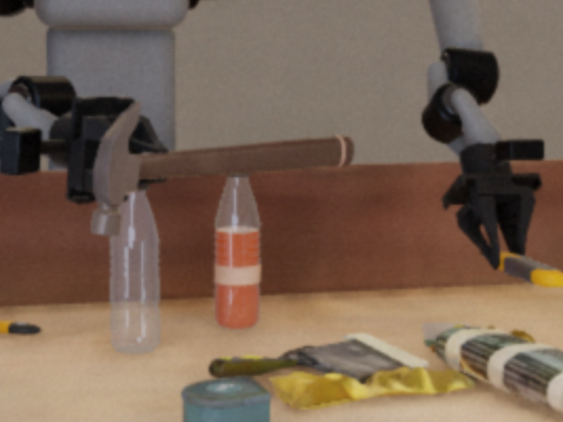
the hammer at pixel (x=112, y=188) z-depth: 4.9 feet
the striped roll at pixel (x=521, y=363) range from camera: 5.5 feet
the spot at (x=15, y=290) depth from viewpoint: 7.0 feet
